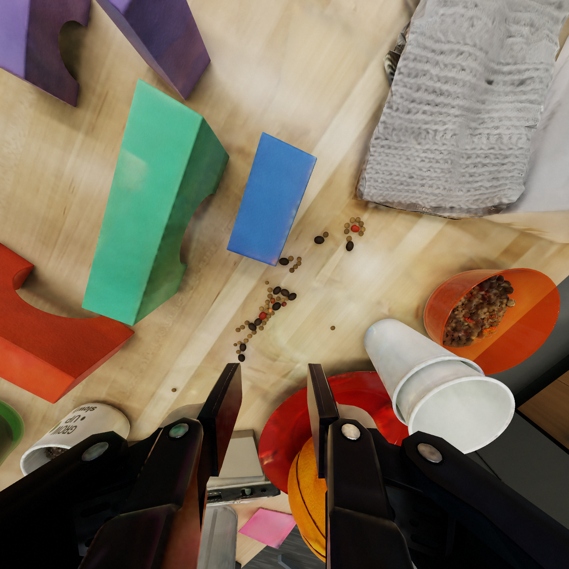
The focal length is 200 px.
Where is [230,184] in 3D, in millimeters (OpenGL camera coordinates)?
(-52, 97, -194)

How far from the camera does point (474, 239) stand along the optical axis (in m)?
0.223

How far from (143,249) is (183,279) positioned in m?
0.087

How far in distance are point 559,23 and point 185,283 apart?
1.227ft

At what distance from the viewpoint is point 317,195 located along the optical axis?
0.659 feet

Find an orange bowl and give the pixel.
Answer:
(492, 353)

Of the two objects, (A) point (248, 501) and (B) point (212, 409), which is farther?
(A) point (248, 501)

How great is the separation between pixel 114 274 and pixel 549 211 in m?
0.326

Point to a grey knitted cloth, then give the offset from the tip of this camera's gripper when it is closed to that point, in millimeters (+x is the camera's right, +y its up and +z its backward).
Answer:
[457,132], offset (150, 176, -65)

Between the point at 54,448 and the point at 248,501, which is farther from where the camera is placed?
the point at 248,501

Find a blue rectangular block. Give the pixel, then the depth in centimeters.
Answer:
[269,171], 12.5 centimeters

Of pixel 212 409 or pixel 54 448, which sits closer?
pixel 212 409

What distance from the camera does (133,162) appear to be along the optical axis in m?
0.120

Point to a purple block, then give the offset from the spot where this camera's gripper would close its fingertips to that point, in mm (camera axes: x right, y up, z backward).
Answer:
[176,45], offset (-66, 207, -30)

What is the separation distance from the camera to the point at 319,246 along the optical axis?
0.217 meters

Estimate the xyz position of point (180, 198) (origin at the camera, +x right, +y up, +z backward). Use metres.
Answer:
(-0.069, 0.057, -0.133)

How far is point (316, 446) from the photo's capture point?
71 mm

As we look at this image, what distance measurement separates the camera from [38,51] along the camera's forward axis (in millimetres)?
136

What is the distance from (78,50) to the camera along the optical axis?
6.29 inches

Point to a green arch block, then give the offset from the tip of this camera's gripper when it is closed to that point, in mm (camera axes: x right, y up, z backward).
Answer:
(122, 275), offset (-107, 55, -37)

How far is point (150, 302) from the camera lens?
0.164m

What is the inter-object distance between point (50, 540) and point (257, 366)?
21.8 centimetres
